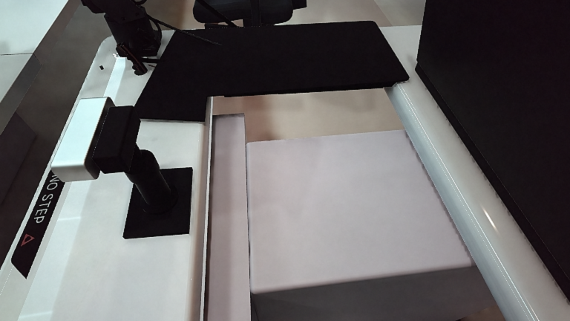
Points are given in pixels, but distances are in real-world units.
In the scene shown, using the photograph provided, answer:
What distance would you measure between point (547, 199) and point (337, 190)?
202mm

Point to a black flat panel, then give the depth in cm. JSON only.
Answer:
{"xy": [188, 67], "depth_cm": 45.2}

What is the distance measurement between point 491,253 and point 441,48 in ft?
0.805

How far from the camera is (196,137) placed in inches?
14.66

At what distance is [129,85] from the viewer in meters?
0.432

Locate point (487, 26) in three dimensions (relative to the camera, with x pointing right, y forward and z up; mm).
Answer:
(192, 280, 127)

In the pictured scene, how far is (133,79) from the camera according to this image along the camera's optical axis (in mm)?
442

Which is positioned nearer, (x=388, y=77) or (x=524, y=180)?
(x=524, y=180)

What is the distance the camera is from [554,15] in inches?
8.25

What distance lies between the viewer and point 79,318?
0.804 ft

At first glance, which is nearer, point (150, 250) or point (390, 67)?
point (150, 250)

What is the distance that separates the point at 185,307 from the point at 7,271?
0.561 ft

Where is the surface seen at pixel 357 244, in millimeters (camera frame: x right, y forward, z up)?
(82, 334, -94)

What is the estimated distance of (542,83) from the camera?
23.3 cm

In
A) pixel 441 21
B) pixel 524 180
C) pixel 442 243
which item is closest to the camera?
pixel 524 180

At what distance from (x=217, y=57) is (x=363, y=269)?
0.373 meters

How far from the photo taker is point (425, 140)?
1.273 feet

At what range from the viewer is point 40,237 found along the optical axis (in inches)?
11.30
